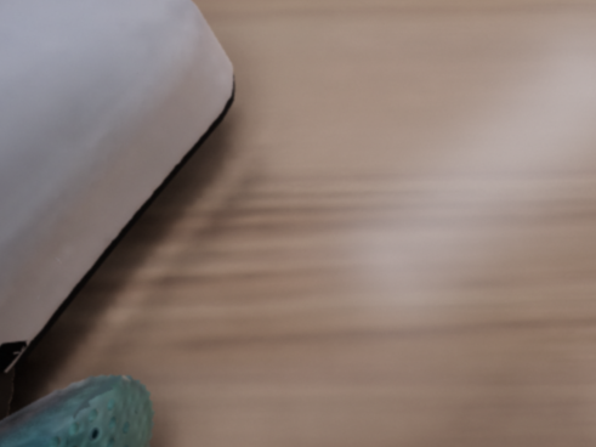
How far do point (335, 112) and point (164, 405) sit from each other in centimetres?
7.4

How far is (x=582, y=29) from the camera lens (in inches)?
5.11

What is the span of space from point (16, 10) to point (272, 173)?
0.060 m

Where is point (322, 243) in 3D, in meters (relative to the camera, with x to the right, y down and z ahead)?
(0.007, 0.004, 0.126)

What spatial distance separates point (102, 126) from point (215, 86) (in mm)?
25

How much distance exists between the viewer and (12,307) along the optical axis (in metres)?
0.105

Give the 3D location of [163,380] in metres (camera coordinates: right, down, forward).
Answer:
(-0.026, 0.031, 0.123)

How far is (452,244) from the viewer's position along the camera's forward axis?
0.394 ft

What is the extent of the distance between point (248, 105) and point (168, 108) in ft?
0.118

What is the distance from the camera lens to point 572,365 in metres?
0.108

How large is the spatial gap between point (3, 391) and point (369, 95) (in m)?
0.095

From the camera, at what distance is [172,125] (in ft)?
0.365

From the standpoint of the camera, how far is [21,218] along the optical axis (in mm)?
99

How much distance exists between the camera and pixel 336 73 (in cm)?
13.8

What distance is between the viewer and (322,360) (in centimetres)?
11.8

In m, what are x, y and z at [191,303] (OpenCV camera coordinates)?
(-0.022, 0.016, 0.127)

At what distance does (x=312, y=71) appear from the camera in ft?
0.459
